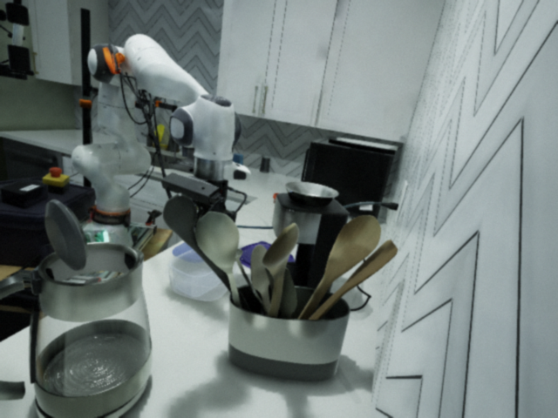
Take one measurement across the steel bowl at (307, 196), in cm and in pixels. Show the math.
Real span: about 11.2 cm
Edge pixels: (287, 190), (333, 198)
Span in pixels = sqrt((333 - 287)^2 + (198 - 190)^2) = 47 px
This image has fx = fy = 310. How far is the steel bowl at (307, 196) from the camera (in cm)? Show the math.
Distance from the camera = focal length * real span / span in pixels = 310 * 11.2 / 47 = 73.9 cm
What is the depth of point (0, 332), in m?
1.399
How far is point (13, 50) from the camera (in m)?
0.437
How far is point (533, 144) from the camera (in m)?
0.189
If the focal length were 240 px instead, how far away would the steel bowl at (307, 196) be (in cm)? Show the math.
Distance from the camera = focal length * real span / span in pixels = 240 * 11.2 / 47 = 57.2 cm
